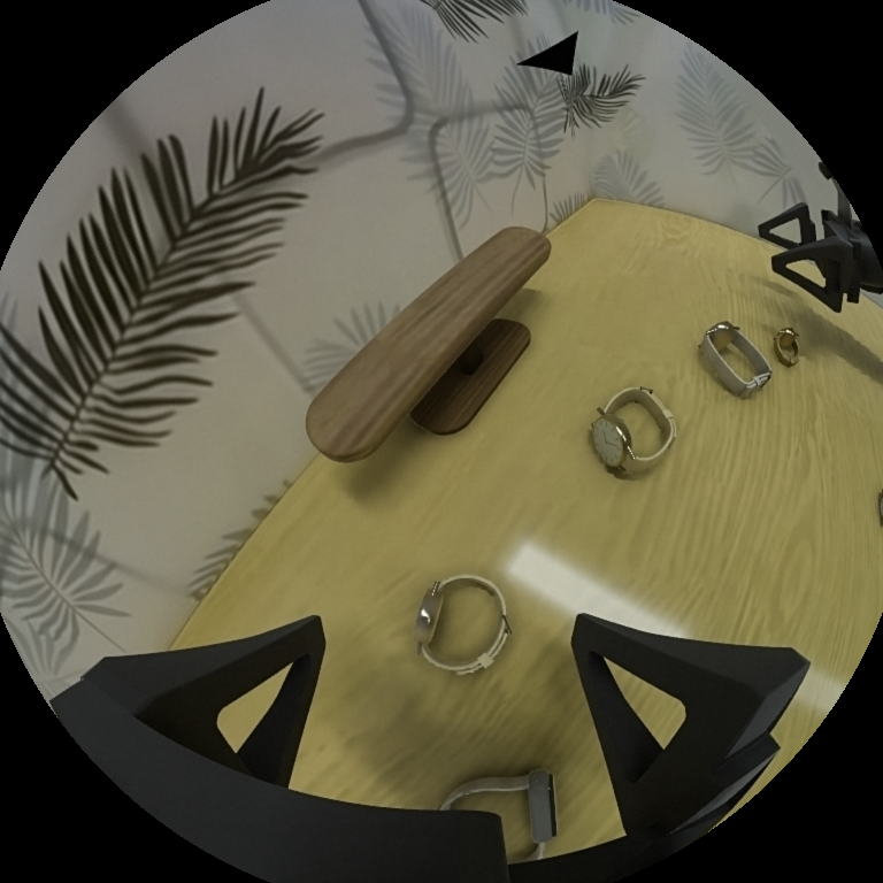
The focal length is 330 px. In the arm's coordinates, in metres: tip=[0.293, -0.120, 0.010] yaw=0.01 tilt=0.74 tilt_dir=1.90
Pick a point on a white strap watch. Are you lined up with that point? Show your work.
White strap watch: pixel (721, 339)
Spot straight below the gripper: (484, 635)
Error right in the picture ≈ 0.219 m
Error up in the picture ≈ 0.173 m
Picture right, in the arm's axes = (cos(yaw), sin(yaw)) = (cos(0.01), sin(0.01)) = (1.000, 0.010)
Picture up, in the arm's axes = (-sin(yaw), cos(yaw)) = (-0.010, 1.000)
Move = error right × picture right + error up × picture up = 0.219 × (1.000, 0.010) + 0.173 × (-0.010, 1.000) = (0.217, 0.175) m
New position = tip + move = (0.293, -0.120) + (0.217, 0.175) = (0.510, 0.055) m
Length of the move = √(0.217² + 0.175²) = 0.279 m
Lined up (within 0.02 m)? 0.279 ≥ 0.02, so no
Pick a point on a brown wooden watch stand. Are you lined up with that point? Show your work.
Brown wooden watch stand: pixel (473, 356)
Spot straight below the gripper: (484, 635)
Error right in the picture ≈ 0.008 m (as if seen from straight overhead; perspective puts the point's pixel left of the landing spot)
Error up in the picture ≈ 0.191 m
Picture right, in the arm's axes = (cos(yaw), sin(yaw)) = (cos(0.01), sin(0.01)) = (1.000, 0.010)
Picture up, in the arm's axes = (-sin(yaw), cos(yaw)) = (-0.010, 1.000)
Move = error right × picture right + error up × picture up = 0.008 × (1.000, 0.010) + 0.191 × (-0.010, 1.000) = (0.006, 0.191) m
New position = tip + move = (0.293, -0.120) + (0.006, 0.191) = (0.299, 0.071) m
Length of the move = √(0.006² + 0.191²) = 0.191 m
Lined up (within 0.02 m)? 0.191 ≥ 0.02, so no
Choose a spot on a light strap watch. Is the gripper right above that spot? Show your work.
Light strap watch: pixel (421, 638)
Spot straight below the gripper: (484, 635)
Error right in the picture ≈ -0.027 m
Error up in the picture ≈ -0.001 m
Picture right, in the arm's axes = (cos(yaw), sin(yaw)) = (cos(0.01), sin(0.01)) = (1.000, 0.010)
Picture up, in the arm's axes = (-sin(yaw), cos(yaw)) = (-0.010, 1.000)
Move = error right × picture right + error up × picture up = -0.027 × (1.000, 0.010) + (-0.001) × (-0.010, 1.000) = (-0.027, -0.001) m
New position = tip + move = (0.293, -0.120) + (-0.027, -0.001) = (0.266, -0.121) m
Length of the move = √((-0.027)² + (-0.001)²) = 0.027 m
Lined up (within 0.02 m)? 0.027 ≥ 0.02, so no
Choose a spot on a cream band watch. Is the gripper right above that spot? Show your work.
Cream band watch: pixel (611, 435)
Spot straight below the gripper: (484, 635)
Error right in the picture ≈ 0.085 m
Error up in the picture ≈ 0.099 m
Picture right, in the arm's axes = (cos(yaw), sin(yaw)) = (cos(0.01), sin(0.01)) = (1.000, 0.010)
Picture up, in the arm's axes = (-sin(yaw), cos(yaw)) = (-0.010, 1.000)
Move = error right × picture right + error up × picture up = 0.085 × (1.000, 0.010) + 0.099 × (-0.010, 1.000) = (0.084, 0.100) m
New position = tip + move = (0.293, -0.120) + (0.084, 0.100) = (0.377, -0.020) m
Length of the move = √(0.084² + 0.100²) = 0.131 m
Lined up (within 0.02 m)? 0.131 ≥ 0.02, so no
